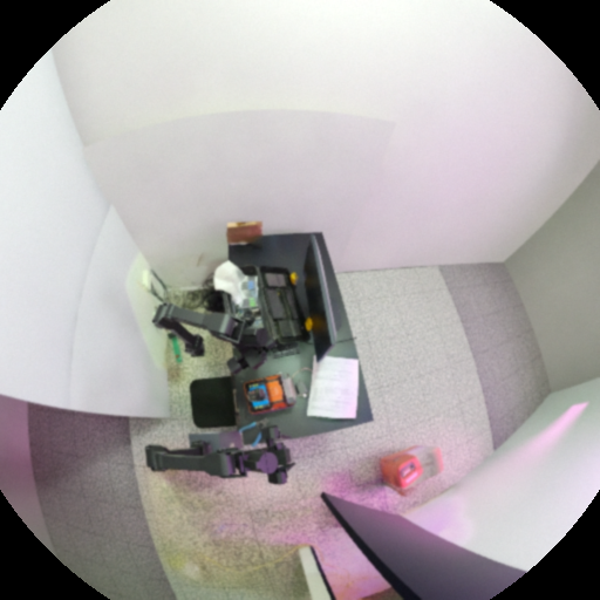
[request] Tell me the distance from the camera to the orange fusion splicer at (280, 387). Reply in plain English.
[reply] The orange fusion splicer at (280, 387) sits about 0.930 m away.
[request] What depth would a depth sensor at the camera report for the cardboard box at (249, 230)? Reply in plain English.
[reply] Roughly 1.301 m from the viewpoint.
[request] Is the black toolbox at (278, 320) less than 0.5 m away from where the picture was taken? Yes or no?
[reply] no
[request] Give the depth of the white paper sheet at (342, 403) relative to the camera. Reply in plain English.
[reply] 1.004 m from the camera.
